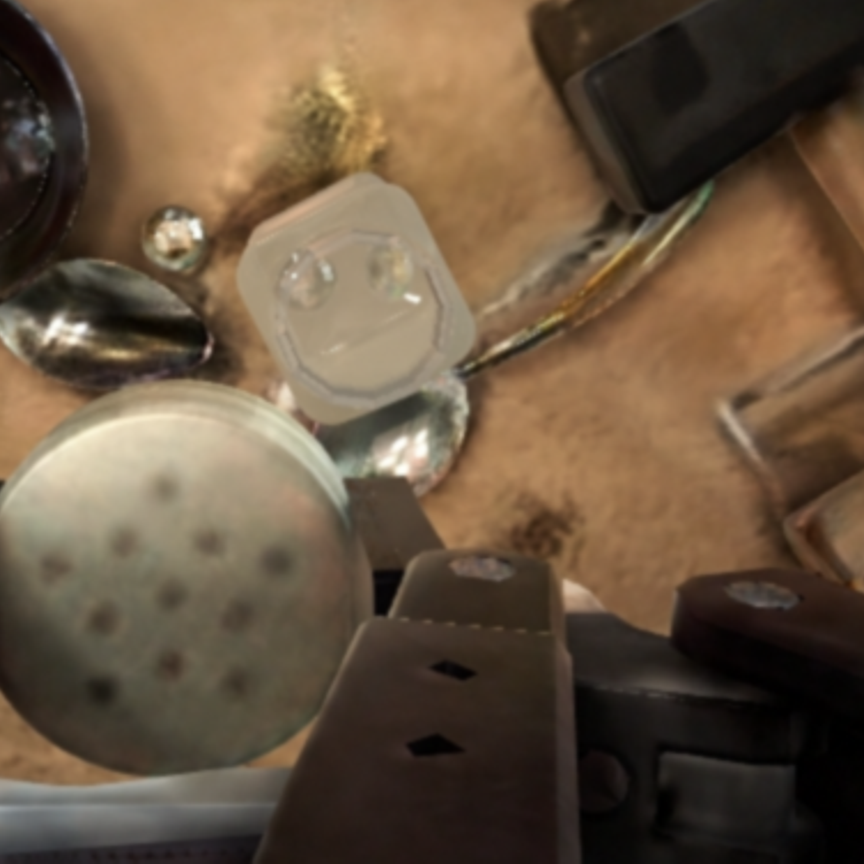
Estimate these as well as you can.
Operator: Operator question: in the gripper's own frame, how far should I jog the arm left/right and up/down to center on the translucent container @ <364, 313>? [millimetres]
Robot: It's 31 millimetres right and 16 millimetres up.
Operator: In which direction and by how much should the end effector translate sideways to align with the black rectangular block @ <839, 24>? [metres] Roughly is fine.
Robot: 0.15 metres right.
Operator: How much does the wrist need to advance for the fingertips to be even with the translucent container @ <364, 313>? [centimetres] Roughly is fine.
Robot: Around 11 centimetres to go.
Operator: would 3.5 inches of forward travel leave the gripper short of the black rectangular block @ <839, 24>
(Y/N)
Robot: Y
